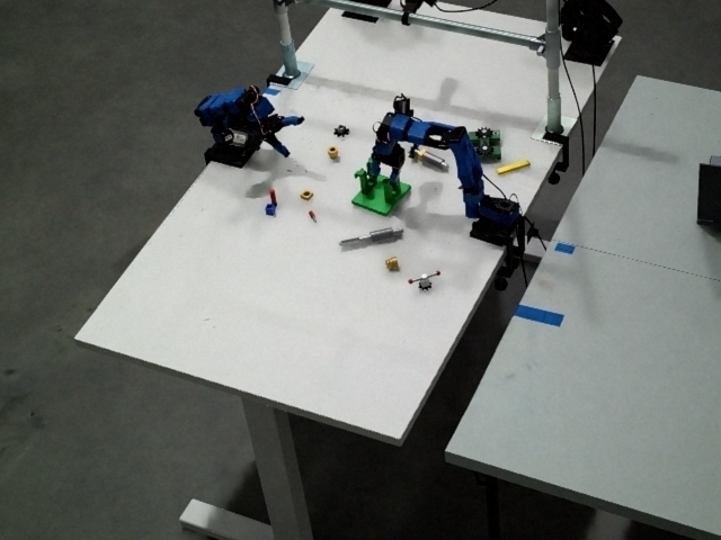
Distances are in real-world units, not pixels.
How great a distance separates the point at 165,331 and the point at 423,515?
0.893m

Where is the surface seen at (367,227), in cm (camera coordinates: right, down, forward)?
(1.6, -9.4, 332.8)

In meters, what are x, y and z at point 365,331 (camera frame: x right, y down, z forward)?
(0.011, 0.128, 3.107)

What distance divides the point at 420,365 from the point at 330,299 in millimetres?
274

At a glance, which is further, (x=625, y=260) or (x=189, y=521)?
(x=189, y=521)

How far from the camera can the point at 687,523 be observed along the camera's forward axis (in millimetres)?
2699

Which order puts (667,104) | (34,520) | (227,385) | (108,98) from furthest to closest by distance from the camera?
(108,98)
(34,520)
(667,104)
(227,385)

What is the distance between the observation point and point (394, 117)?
3.179m

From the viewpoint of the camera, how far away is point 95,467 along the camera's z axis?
3869mm

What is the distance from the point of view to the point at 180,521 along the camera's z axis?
3.689m

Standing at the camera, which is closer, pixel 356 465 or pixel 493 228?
pixel 493 228

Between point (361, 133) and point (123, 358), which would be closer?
point (123, 358)

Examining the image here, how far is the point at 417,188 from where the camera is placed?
340.4 centimetres

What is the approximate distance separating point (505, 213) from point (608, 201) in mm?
262

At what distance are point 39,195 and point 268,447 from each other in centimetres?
170.4

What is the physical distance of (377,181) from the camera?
11.192ft

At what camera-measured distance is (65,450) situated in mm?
3918

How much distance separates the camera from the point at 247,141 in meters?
3.367

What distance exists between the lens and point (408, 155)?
348.7 centimetres

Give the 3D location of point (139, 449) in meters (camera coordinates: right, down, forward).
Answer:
(-0.578, 0.469, 3.897)

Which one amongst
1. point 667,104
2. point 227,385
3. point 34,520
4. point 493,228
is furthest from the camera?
point 34,520

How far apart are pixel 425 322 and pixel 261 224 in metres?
0.490

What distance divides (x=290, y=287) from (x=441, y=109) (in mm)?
663
